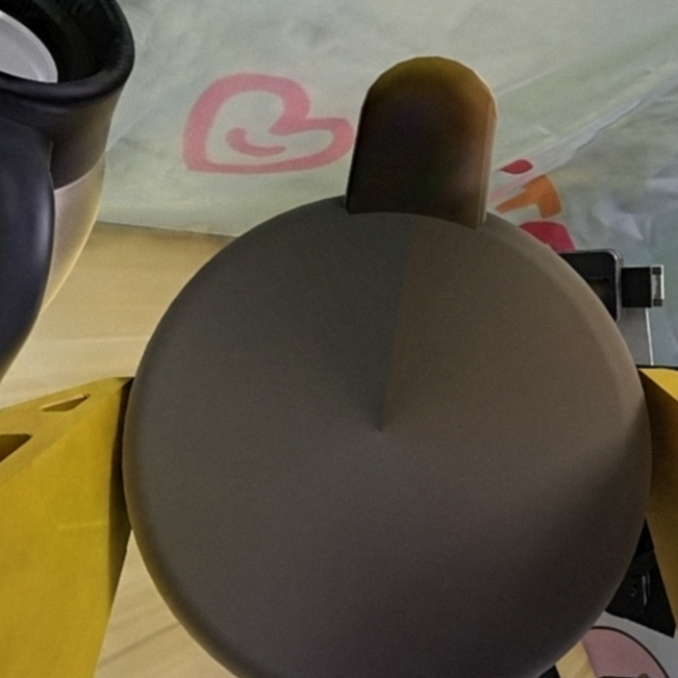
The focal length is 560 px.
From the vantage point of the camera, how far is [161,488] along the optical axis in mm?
88

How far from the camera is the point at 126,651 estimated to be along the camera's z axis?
376mm

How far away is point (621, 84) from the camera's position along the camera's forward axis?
0.416 m

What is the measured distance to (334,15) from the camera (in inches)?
11.21

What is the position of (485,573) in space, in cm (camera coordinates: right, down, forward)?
(2.1, 3.2, 8.1)

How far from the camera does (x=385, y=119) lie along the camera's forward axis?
0.299ft

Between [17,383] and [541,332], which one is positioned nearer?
[541,332]

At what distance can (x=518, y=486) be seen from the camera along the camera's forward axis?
0.082m

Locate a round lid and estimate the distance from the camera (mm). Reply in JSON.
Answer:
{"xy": [312, 386], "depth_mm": 87}

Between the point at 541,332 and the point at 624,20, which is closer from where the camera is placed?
the point at 541,332

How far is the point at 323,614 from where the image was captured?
0.083m

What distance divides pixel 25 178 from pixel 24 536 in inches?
4.52

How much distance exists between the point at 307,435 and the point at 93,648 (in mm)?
45

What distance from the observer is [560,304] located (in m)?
0.084

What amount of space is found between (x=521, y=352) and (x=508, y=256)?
0.59 inches

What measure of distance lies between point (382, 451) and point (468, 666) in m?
0.030

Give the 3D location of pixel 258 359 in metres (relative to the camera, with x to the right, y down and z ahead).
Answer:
(-0.012, 0.003, 0.089)

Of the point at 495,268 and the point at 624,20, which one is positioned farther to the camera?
the point at 624,20
